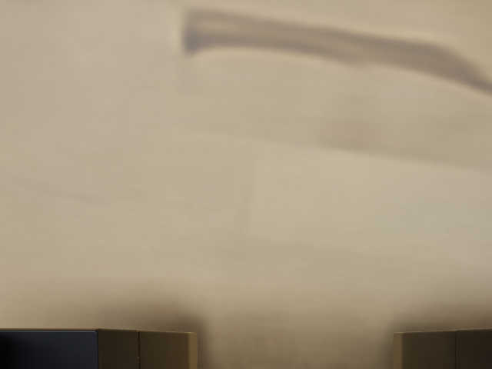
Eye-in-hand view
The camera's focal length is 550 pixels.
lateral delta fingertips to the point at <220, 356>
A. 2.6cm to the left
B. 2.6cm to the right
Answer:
A
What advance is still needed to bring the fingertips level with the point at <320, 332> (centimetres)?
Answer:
1.1cm
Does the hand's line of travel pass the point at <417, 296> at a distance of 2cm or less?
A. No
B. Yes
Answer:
A
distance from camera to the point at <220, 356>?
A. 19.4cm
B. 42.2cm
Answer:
A
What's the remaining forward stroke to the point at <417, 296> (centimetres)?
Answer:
0.6cm
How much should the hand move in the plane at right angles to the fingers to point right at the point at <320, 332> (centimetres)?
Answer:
0.9cm to the right / 0.0cm up
